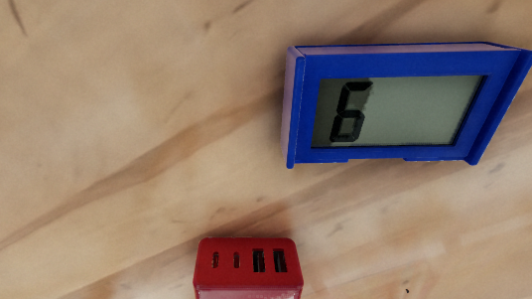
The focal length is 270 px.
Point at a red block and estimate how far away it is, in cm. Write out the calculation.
Position in the image: (243, 297)
Opposite edges: (194, 295), (300, 295)
Span in pixels = 300 - 194 = 106 px
Real span ≈ 4.3 cm
Depth = focal length * real span / span in pixels = 270 * 4.3 / 106 = 11.0 cm
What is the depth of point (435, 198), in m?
0.116
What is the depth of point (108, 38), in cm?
8.2
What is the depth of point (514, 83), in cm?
7.2
